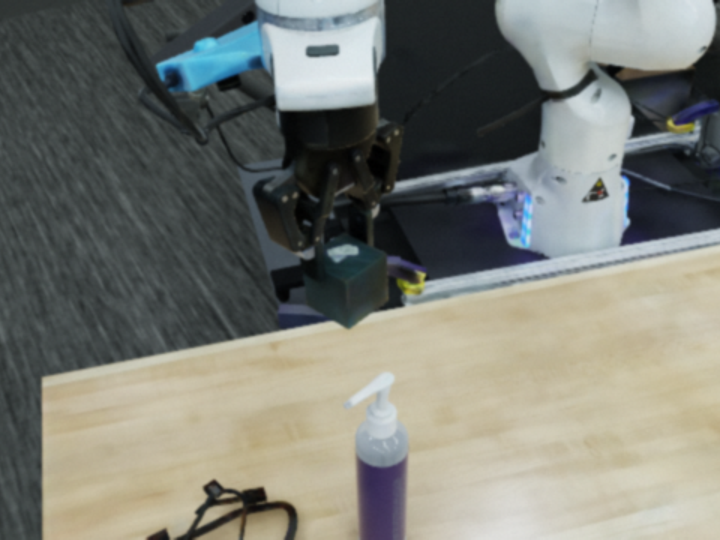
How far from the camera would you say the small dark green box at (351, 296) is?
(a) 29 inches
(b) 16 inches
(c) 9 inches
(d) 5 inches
a

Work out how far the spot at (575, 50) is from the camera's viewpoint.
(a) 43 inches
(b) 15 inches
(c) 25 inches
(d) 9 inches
a

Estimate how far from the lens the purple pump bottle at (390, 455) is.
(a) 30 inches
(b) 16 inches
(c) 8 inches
a

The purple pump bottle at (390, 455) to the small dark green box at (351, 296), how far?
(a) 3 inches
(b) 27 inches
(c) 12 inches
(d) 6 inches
d

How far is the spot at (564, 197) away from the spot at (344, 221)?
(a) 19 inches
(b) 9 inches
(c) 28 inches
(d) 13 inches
d

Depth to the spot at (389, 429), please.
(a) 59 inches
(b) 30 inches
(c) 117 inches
b

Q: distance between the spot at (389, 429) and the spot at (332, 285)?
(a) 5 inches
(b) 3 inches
a

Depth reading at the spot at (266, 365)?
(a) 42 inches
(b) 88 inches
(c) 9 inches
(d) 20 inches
a

